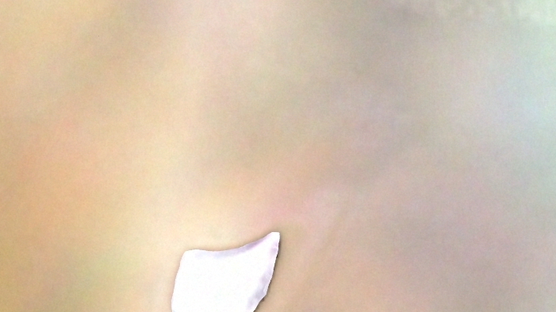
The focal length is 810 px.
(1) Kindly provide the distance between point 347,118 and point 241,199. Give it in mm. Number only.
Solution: 155
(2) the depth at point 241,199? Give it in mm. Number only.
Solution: 864
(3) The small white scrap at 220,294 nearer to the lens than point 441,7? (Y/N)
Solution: Y
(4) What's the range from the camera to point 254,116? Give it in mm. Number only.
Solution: 909
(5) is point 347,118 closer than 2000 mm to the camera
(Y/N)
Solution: Y
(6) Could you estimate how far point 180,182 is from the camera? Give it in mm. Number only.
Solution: 870
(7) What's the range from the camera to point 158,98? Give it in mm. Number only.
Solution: 914
